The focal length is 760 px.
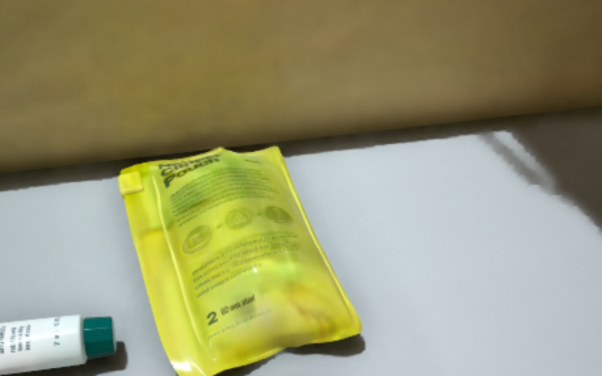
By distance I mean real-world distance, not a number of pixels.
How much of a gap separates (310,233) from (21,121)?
0.360ft

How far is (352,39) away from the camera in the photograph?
298 millimetres

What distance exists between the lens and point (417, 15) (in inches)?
11.81

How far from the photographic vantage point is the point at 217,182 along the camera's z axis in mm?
259

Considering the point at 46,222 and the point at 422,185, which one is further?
the point at 422,185

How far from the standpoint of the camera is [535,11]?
31.8cm

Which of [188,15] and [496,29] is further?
[496,29]

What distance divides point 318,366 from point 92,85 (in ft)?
0.420

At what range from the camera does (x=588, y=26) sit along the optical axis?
334mm

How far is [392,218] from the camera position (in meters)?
0.288

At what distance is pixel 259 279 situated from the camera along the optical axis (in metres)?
0.229

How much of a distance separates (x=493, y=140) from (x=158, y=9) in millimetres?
158

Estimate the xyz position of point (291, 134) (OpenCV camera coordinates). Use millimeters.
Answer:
(-4, -22, 318)

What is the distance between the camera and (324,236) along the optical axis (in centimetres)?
27.6

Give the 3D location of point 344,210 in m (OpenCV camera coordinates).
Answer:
(0.017, 0.009, 0.289)

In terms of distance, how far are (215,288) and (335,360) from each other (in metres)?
0.043

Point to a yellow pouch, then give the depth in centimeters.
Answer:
(266,262), 23.2 centimeters

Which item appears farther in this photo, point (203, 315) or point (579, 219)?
point (579, 219)
